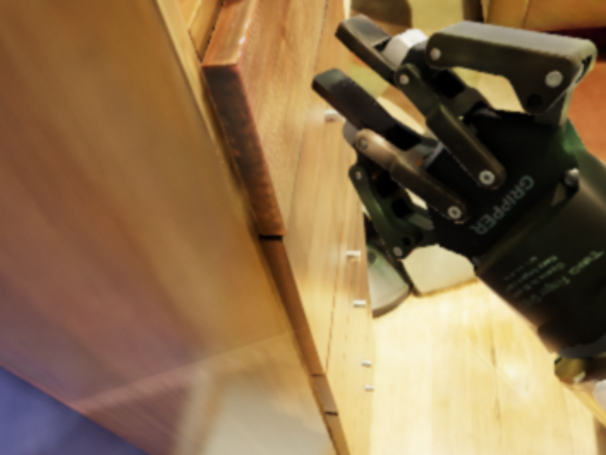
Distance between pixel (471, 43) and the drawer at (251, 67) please 3.6 inches
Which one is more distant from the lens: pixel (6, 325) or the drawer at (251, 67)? pixel (6, 325)
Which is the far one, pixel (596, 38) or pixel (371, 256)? pixel (596, 38)
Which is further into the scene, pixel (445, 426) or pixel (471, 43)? pixel (445, 426)
